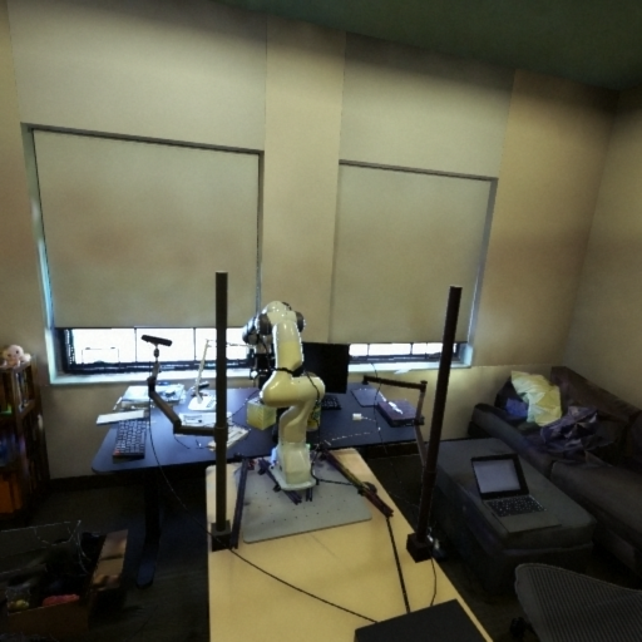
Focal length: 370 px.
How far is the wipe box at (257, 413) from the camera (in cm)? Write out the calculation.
True span: about 15.1 cm
Edge pixels: (247, 413), (275, 413)
Span in the image = 275 - 247 = 28 px
Depth = focal length * true span / span in the image = 370 * 15.1 / 28 = 199.5 cm
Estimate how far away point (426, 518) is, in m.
1.142
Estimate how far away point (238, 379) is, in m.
2.565
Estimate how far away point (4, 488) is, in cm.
208.2
